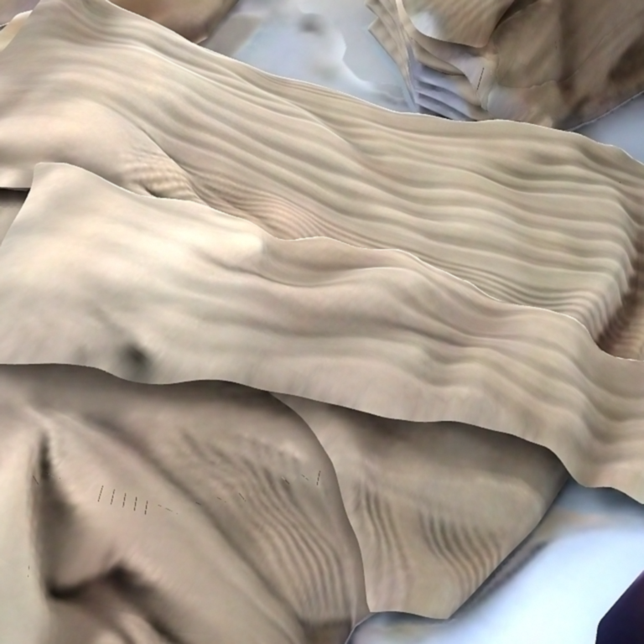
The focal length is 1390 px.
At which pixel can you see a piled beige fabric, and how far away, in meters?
(181, 589), 0.547 meters

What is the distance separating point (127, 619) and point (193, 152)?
21.4 cm

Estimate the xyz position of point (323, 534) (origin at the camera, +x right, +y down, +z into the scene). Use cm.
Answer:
(0.1, 8.8, 57.2)

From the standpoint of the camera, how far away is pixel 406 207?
66.5cm

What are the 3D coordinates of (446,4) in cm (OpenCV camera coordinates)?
(6.7, -17.0, 74.5)

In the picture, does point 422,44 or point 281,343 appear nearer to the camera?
point 281,343

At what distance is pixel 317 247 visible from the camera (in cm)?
58.9

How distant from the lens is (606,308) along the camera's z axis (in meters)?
0.65

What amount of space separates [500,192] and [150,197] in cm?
18.9

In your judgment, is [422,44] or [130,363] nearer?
[130,363]

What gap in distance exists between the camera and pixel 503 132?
72.0cm

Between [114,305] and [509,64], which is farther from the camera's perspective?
[509,64]

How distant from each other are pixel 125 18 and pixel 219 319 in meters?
0.23

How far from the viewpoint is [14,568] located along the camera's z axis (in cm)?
53.5

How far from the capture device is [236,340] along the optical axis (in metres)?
0.56

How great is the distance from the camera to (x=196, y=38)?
2.732ft

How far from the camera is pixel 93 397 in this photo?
22.35 inches

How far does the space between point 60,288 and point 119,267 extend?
25mm
